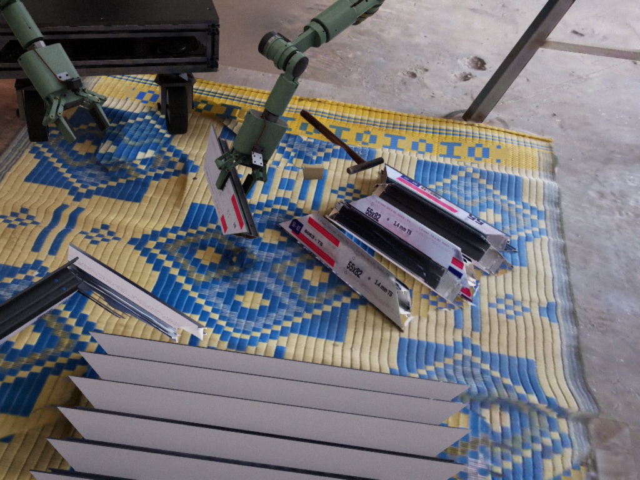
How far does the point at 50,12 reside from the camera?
73.39 inches

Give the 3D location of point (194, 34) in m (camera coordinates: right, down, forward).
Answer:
(-0.296, -0.482, 1.933)

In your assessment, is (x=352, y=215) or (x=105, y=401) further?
(x=352, y=215)

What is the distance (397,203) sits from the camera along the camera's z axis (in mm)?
1986

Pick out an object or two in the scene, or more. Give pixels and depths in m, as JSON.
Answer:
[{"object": "aluminium profile", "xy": [237, 202], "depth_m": 1.827}, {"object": "brown hammer", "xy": [326, 131], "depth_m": 2.243}]

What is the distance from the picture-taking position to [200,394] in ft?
4.697

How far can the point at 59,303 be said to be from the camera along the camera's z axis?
64.80 inches

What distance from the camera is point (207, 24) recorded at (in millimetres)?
1926

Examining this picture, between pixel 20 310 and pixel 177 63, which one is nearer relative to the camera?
pixel 20 310

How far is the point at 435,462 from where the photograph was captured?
138.0 cm

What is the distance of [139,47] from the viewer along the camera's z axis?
204.6cm

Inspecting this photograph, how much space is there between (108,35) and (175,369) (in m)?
0.838

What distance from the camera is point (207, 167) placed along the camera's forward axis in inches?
79.16

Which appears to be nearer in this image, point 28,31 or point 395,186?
point 28,31

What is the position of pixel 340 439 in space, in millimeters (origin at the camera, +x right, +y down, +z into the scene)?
(37, 348, 1438)

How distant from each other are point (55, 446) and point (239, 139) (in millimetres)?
795

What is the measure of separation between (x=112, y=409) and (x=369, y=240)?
2.286 ft

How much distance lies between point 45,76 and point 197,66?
449 mm
